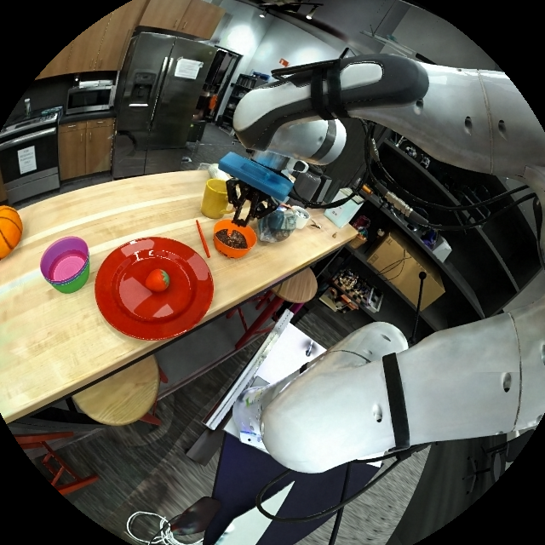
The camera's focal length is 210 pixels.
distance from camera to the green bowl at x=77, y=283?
290 millimetres
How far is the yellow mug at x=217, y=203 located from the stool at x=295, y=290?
608 millimetres
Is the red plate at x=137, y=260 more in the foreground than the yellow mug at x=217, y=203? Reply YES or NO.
YES
